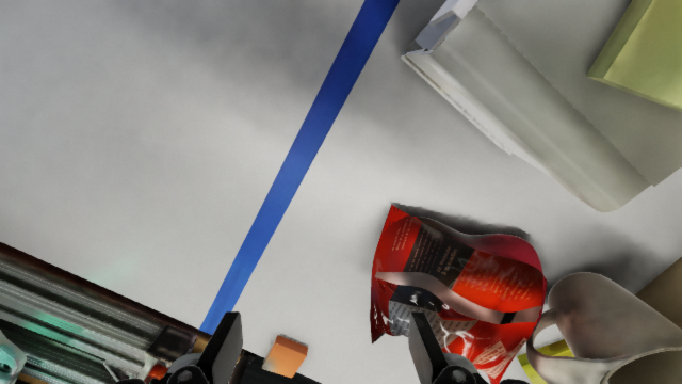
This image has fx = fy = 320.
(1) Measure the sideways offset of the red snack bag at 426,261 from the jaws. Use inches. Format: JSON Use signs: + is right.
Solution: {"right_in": 3.2}
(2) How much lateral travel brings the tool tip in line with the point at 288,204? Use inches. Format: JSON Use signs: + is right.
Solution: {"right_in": -1.8}
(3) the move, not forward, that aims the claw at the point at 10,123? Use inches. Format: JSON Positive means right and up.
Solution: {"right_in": -12.1, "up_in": 3.8}
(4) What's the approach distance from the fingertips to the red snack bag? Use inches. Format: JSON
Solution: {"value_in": 3.8}
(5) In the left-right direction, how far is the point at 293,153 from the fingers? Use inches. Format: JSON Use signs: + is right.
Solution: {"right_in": -1.4}
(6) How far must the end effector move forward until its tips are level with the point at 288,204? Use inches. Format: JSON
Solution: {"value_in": 5.7}
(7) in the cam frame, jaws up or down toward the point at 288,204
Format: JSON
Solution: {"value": "up"}
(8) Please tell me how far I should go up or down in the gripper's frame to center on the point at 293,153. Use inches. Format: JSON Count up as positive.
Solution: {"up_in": 2.8}
